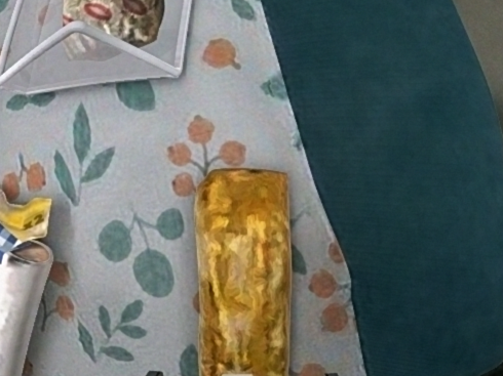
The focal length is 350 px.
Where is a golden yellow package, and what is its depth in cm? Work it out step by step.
Position in the image: (233, 264)
Edges: (199, 295), (291, 292)
Size in pixels = √((291 − 199)² + (295 − 292)²) = 92 px
Physical size ≈ 6.4 cm
Depth = focal length × physical size ÷ size in pixels = 350 × 6.4 ÷ 92 = 24.3 cm
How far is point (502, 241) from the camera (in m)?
0.259
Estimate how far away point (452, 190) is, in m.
0.257
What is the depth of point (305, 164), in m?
0.255
